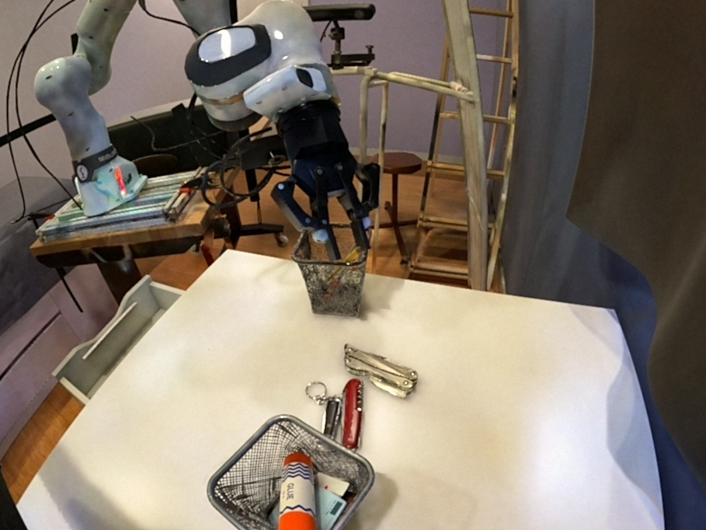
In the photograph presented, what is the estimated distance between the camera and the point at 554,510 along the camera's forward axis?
0.734 feet

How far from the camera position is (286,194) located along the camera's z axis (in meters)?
0.34

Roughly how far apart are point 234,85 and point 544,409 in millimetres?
538

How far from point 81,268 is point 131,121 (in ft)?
3.03

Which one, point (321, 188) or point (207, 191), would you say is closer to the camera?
point (321, 188)

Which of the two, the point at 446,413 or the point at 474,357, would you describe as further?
the point at 474,357

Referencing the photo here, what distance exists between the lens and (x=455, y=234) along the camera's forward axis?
2033mm

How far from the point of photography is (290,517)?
178 millimetres

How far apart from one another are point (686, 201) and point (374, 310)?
17.69 inches

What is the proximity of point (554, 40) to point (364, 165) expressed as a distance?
39.52 inches

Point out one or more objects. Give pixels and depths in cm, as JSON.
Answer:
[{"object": "red pocket knife", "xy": [351, 411], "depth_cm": 33.7}, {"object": "basket", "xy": [363, 486], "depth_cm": 18.6}]

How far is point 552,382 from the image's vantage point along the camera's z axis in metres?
0.35

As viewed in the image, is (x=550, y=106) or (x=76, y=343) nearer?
(x=550, y=106)

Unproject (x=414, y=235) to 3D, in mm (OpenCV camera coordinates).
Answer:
(387, -183, 2047)

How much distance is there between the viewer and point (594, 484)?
0.764 ft

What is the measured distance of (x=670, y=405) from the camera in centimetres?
15.7

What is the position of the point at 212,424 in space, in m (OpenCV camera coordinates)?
(-0.168, 0.190, 0.337)

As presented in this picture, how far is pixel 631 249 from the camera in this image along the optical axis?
332 mm
